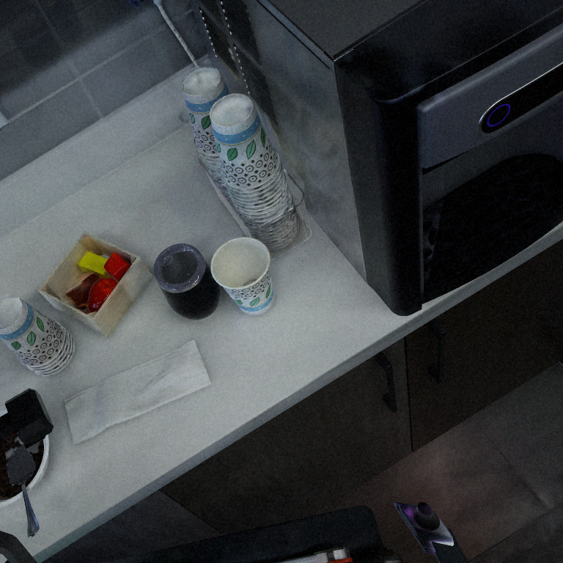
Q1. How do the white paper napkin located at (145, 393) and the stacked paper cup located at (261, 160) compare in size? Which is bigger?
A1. Going by longest dimension, the larger of the white paper napkin located at (145, 393) and the stacked paper cup located at (261, 160) is the white paper napkin.

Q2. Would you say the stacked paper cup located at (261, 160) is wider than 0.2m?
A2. no

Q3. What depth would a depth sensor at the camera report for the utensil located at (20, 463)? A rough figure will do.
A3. Relative to the camera, the utensil located at (20, 463) sits at a depth of 0.99m.

